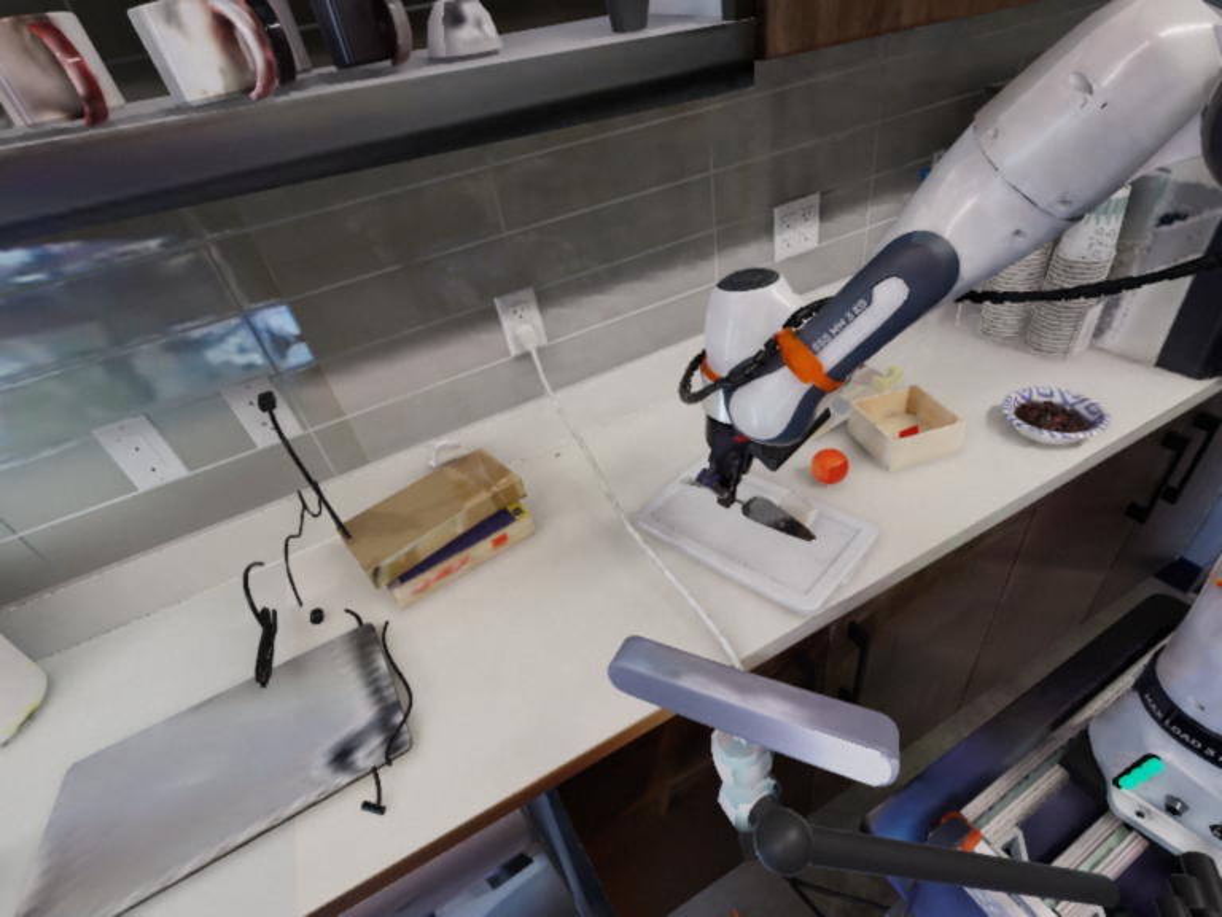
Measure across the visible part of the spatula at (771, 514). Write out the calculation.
Real span ≈ 11.9 cm
Edges: (732, 498), (809, 530)
Apparent span = √((809 − 732)² + (530 − 498)²) = 83 px
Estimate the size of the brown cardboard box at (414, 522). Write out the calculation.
Real span ≈ 27.5 cm
Edges: (356, 559), (504, 465)
Apparent span = √((504 − 356)² + (559 − 465)²) = 175 px
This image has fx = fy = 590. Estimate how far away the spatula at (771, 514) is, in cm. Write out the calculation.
Depth = focal length × real span ÷ apparent span = 590 × 11.9 ÷ 83 = 84.6 cm
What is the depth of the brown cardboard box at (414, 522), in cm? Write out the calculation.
Depth = focal length × real span ÷ apparent span = 590 × 27.5 ÷ 175 = 92.7 cm
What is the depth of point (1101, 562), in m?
1.327
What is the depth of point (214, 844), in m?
0.668
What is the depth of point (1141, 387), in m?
1.063
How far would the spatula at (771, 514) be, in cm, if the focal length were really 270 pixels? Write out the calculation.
Depth = focal length × real span ÷ apparent span = 270 × 11.9 ÷ 83 = 38.7 cm
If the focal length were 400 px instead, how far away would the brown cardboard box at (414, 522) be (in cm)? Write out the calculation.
Depth = focal length × real span ÷ apparent span = 400 × 27.5 ÷ 175 = 62.9 cm
